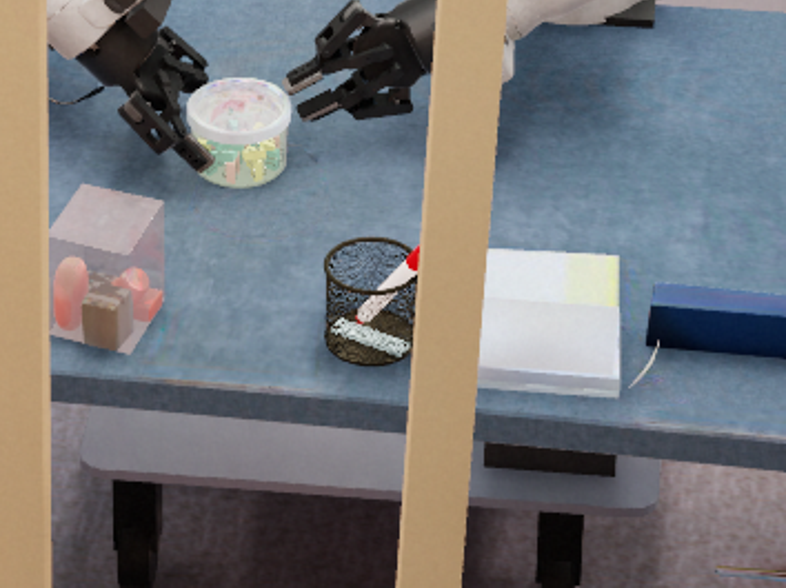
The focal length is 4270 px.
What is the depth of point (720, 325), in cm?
378.8
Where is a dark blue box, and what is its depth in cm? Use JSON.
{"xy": [733, 333], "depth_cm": 379.1}
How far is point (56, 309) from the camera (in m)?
3.836
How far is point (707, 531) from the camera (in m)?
4.777
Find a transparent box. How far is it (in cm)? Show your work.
Position in the image: (103, 294)
Edge pixels: (106, 189), (106, 348)
Size in the image = 348 - 189 = 159 px
Actual size: about 14.4 cm
Depth = focal length * actual size / size in the image = 4270 * 14.4 / 159 = 386.7 cm
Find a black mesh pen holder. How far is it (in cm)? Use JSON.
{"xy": [376, 358], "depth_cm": 381.1}
